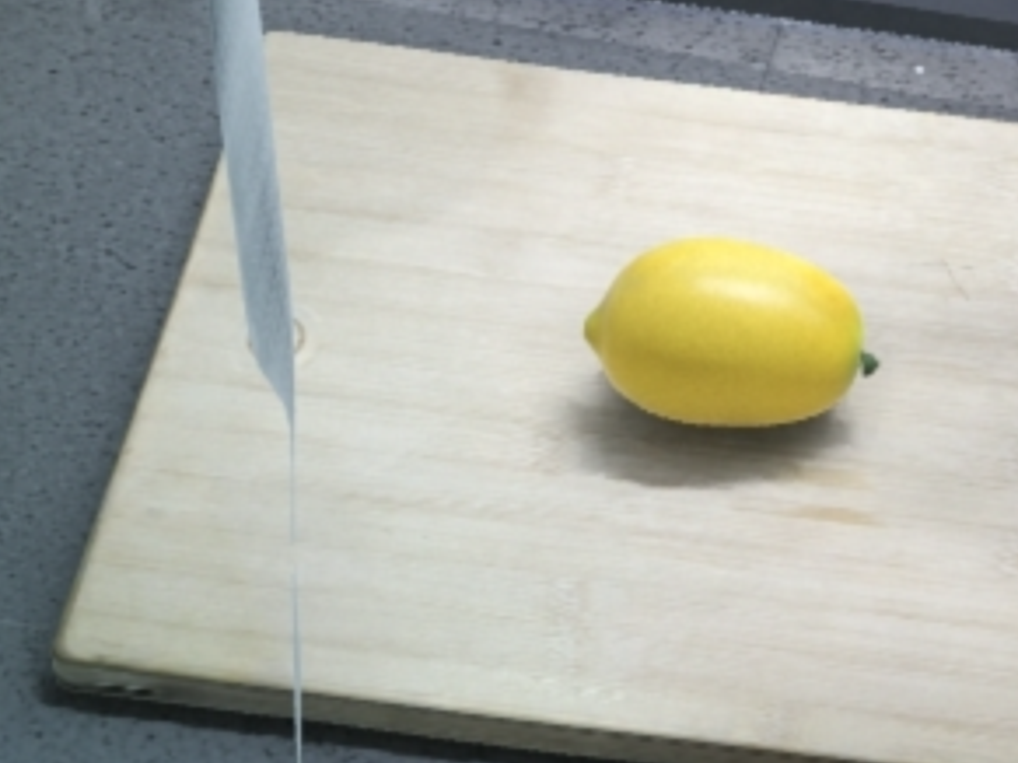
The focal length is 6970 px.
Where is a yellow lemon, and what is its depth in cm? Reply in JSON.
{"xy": [718, 302], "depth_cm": 218.2}
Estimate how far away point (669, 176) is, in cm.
230.4
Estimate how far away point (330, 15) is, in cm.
238.6
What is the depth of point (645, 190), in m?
2.30
